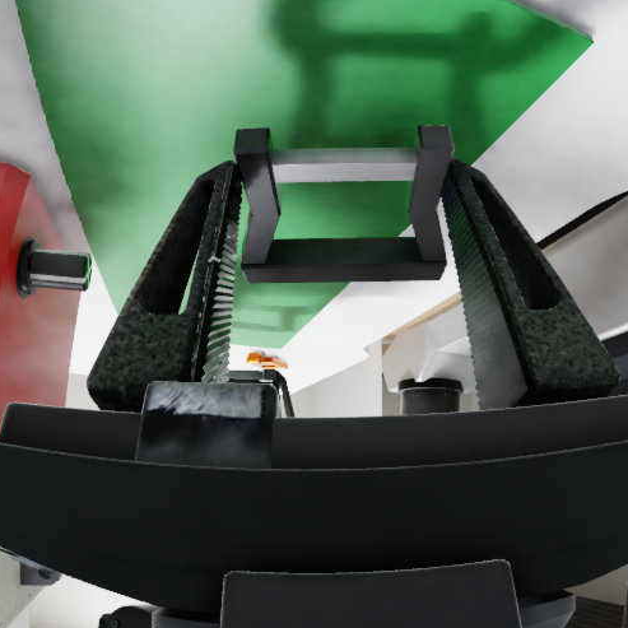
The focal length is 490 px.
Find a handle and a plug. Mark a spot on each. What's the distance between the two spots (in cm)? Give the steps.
Handle: at (424, 196), depth ≈ 12.3 cm
Plug: at (63, 265), depth ≈ 18.5 cm
Difference across the image ≈ 13.7 cm
Depth difference = 18.5 − 12.3 = 6.2 cm
Distance = √(difference across the image² + depth difference²) = √(13.7² + 6.2²) = 15.0 cm
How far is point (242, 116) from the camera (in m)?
0.145
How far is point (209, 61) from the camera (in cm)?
12.2
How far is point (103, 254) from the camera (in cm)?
25.1
